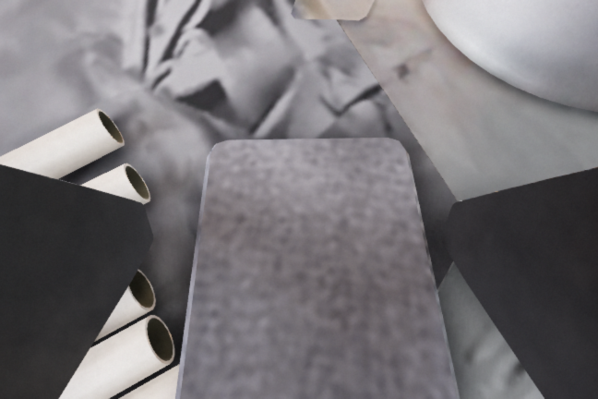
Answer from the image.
<question>my fingertips and the beige rod @ 95,140, less than 3 centimeters apart? (Y/N)</question>
<answer>N</answer>
<question>Along the gripper's pointing direction, would the point at 374,93 lie beyond a 3 centimeters advance? (Y/N)</question>
<answer>Y</answer>
<question>Is the point at 390,205 within 5 centimeters of the gripper's line of approach? (Y/N)</question>
<answer>Y</answer>
<question>If I'm looking through this camera, how far away is the point at 188,251? Reply in plain English.</question>
<answer>Measured from the camera, the point at 188,251 is 9 centimeters away.</answer>
<question>distance left right from fingers to the point at 188,251? Reply in plain English.</question>
<answer>The left/right displacement of the point at 188,251 relative to the tool tip is 3 centimeters to the left.</answer>
<question>Which side of the fingers is the point at 374,93 on, and how far over? Reply in plain English.</question>
<answer>I need to move sideways to line up with the point at 374,93, and the move is 3 centimeters to the right.</answer>
